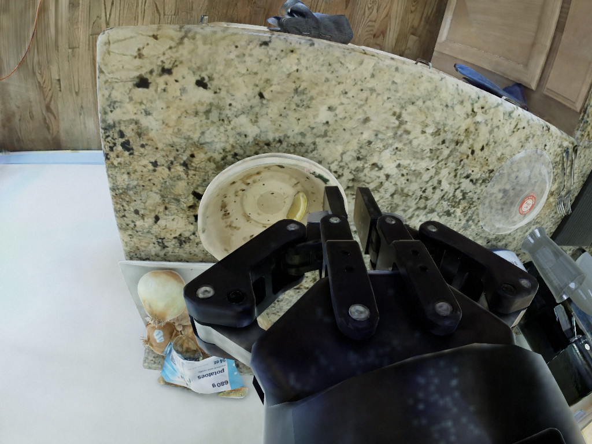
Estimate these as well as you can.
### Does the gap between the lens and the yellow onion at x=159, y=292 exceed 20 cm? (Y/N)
Y

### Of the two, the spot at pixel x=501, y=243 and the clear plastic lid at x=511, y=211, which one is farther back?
the spot at pixel x=501, y=243

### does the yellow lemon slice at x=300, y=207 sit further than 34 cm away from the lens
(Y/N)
Y

